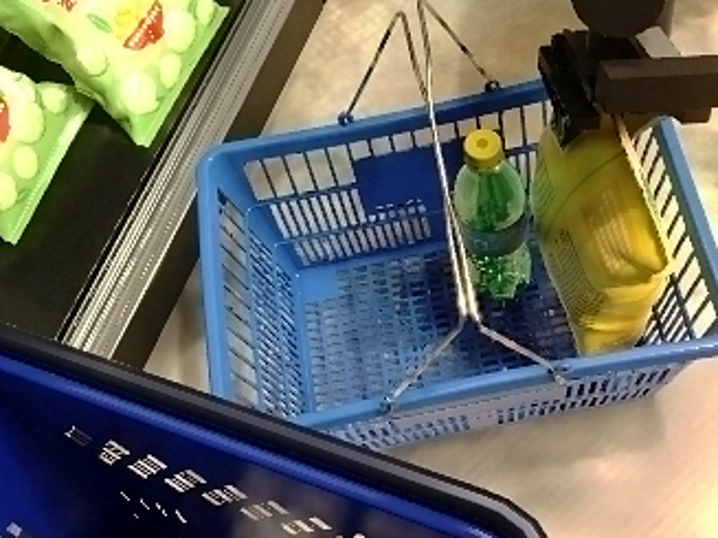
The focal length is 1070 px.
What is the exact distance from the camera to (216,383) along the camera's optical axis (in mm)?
838

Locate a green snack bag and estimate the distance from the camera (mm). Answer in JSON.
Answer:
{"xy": [126, 40], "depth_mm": 929}

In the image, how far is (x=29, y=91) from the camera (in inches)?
36.31

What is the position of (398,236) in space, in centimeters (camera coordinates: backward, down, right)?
(-109.3, -3.4, 4.1)

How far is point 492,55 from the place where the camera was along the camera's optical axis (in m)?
1.180

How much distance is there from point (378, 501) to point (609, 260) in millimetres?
315

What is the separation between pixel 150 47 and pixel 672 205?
0.527 m

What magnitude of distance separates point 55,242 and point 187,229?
19.2 cm

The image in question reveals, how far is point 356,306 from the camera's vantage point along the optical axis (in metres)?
1.056

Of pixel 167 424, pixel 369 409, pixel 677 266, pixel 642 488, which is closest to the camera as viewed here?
pixel 167 424

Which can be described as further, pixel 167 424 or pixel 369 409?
pixel 369 409

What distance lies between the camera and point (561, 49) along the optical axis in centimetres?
78.6

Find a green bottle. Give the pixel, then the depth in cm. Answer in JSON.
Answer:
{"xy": [477, 192], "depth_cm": 87.3}

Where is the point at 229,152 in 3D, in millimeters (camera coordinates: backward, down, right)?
(-944, -104, -115)

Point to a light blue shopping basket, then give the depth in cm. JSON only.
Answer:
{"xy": [315, 284], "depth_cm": 107.6}

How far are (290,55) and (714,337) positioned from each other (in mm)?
613

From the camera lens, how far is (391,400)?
0.794 m

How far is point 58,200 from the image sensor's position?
934 mm

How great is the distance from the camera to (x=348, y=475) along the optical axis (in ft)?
1.890

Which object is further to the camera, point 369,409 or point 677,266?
point 677,266

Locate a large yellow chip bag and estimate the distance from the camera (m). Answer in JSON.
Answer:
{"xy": [613, 262], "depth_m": 0.782}
